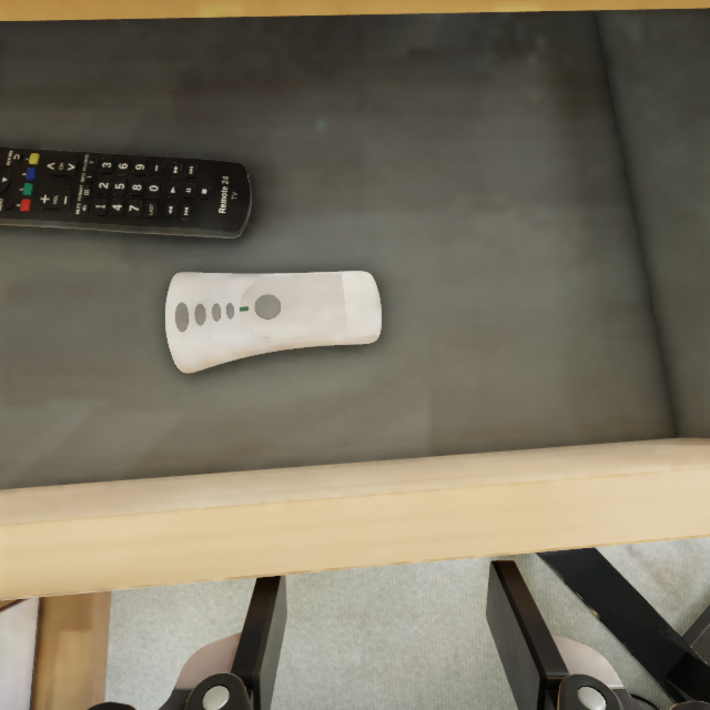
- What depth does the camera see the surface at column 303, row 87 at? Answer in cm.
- ~33.4 cm
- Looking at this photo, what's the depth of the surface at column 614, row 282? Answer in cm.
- ~31.7 cm
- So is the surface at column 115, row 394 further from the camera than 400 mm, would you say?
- no
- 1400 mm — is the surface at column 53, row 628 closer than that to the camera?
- yes
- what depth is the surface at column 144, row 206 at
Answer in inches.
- ~11.4 in
